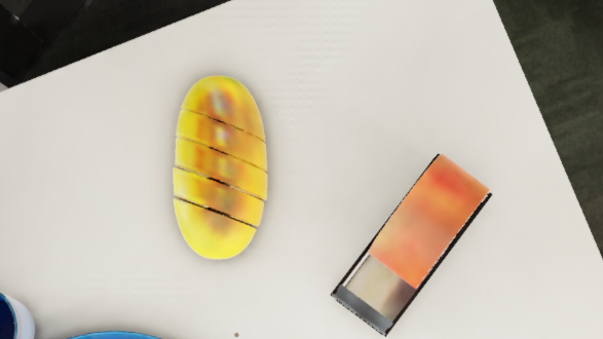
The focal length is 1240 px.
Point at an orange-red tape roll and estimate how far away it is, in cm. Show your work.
Location: (413, 230)
Opposite edges: (357, 316), (466, 171)
Size in pixels = √((466 - 357)² + (316 - 171)²) = 181 px
Real size ≈ 14.6 cm
Distance = focal length × real size / size in pixels = 1240 × 14.6 / 181 = 100.0 cm
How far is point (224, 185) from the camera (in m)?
1.022
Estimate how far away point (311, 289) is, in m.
1.056
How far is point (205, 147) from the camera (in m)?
1.023
